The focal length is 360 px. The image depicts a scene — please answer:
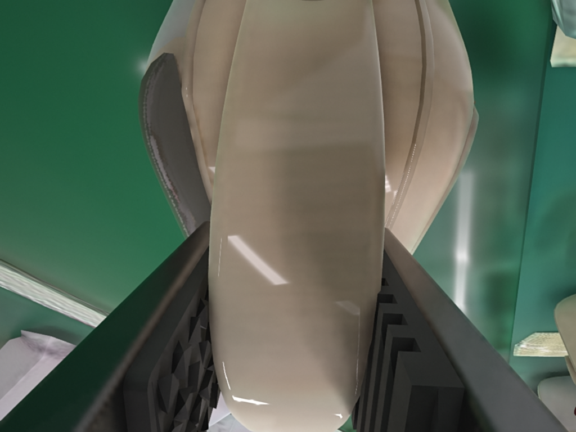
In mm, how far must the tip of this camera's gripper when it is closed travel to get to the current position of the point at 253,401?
22

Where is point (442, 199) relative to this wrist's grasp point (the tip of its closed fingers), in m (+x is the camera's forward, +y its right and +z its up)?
(0.020, 0.036, 0.017)

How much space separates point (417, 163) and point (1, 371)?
1.916 feet

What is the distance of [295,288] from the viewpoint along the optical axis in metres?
0.04

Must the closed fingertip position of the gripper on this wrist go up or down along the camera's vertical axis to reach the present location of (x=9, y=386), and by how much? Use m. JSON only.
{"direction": "down", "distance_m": 0.191}

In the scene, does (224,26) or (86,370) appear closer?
(86,370)

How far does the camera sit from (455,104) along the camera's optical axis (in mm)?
63

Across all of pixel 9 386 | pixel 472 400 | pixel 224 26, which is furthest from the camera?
pixel 9 386

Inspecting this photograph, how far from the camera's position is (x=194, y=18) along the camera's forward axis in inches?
2.47

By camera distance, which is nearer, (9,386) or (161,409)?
(161,409)

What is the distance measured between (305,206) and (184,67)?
3.7cm

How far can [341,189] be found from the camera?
0.04m

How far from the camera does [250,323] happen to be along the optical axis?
0.04 m

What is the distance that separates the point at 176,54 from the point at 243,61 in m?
0.02

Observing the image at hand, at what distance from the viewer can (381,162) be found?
1.64 inches

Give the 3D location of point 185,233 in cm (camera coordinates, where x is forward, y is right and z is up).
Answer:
(9.9, -2.8, -0.5)

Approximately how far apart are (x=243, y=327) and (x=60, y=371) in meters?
0.02

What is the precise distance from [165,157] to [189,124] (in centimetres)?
1.1

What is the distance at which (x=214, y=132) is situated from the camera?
0.208 ft

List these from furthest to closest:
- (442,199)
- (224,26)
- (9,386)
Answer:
(9,386), (442,199), (224,26)

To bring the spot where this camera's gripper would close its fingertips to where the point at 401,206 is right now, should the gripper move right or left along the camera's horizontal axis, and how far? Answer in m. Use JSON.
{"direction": "right", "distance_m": 0.023}

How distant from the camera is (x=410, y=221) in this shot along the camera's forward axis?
0.272 feet

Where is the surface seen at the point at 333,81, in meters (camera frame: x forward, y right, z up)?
(0.045, 0.006, 0.017)

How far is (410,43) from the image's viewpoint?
0.06 metres

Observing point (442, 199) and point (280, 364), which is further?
point (442, 199)

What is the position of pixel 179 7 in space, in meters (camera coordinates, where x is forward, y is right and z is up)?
(0.071, -0.021, 0.041)

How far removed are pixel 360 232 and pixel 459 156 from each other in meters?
0.05
